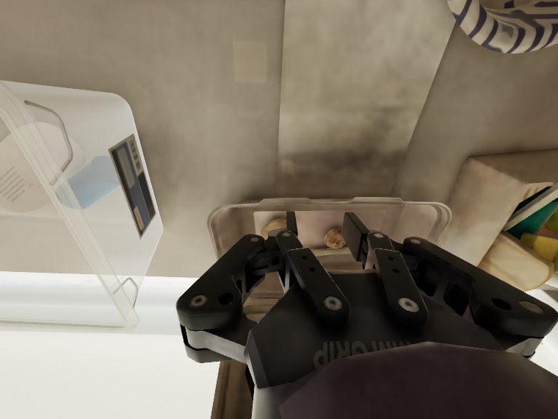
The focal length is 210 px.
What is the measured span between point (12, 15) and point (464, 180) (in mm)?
412

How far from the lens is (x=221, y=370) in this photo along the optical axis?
0.218m

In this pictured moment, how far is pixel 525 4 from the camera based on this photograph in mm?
144

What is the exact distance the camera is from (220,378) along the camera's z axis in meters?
0.212

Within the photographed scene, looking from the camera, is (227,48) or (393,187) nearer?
(227,48)

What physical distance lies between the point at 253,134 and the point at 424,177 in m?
0.189

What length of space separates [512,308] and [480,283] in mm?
12

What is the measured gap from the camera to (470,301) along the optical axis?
86 mm

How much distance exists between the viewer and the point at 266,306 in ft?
0.889

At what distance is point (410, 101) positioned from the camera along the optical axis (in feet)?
0.595

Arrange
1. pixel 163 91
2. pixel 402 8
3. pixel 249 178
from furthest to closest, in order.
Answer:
pixel 249 178
pixel 163 91
pixel 402 8

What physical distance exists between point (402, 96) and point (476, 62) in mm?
58

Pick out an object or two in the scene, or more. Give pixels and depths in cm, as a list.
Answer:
- clear plastic bin (68, 239): 24.4 cm

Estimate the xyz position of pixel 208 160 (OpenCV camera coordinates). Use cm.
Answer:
(-7.5, -5.1, 21.5)

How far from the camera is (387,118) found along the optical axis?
0.622ft

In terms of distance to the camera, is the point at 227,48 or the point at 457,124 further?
the point at 457,124

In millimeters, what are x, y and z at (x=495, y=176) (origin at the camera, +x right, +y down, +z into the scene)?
(192, -29, 184)

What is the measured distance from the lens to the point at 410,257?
11.5 cm
